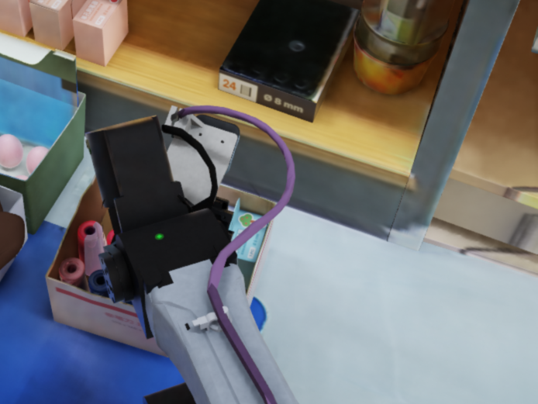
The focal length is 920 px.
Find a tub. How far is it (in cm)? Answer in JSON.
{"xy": [404, 52], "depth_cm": 90.2}
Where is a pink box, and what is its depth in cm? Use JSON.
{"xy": [91, 22], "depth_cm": 91.9}
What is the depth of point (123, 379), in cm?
87.8
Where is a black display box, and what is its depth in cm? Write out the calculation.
Position in the image: (291, 29)
Endpoints: (240, 32), (338, 67)
Size in the image = √((338 − 240)² + (67 − 32)²) = 104 px
True size ≈ 10.8 cm
Distance from the camera = focal length × true size / size in the image = 920 × 10.8 / 104 = 95.5 cm
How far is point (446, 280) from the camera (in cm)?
96.9
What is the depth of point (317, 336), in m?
0.919
